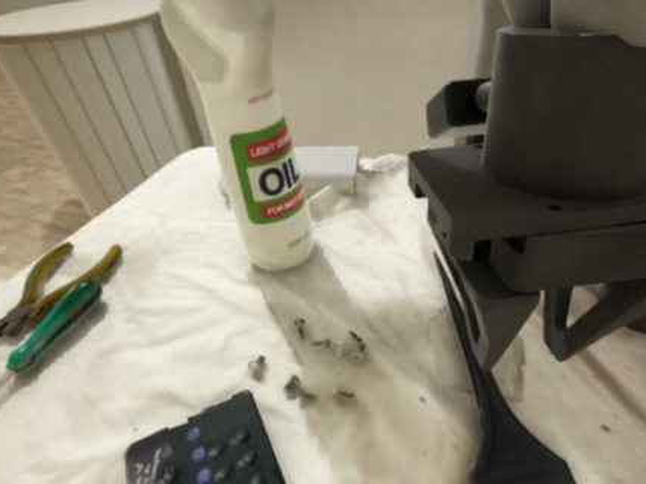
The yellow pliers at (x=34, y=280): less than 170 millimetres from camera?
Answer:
no
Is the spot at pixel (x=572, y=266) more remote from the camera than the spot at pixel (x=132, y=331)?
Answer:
no
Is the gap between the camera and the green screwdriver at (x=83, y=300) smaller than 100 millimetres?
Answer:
no
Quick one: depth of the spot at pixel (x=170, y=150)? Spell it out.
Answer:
one thousand five hundred eighty-two millimetres
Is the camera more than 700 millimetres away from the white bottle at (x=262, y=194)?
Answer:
no
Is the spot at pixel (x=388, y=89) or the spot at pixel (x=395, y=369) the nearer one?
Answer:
the spot at pixel (x=395, y=369)
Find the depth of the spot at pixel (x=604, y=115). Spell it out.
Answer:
ninety-nine millimetres
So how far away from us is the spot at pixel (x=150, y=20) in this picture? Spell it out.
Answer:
one thousand three hundred forty-five millimetres
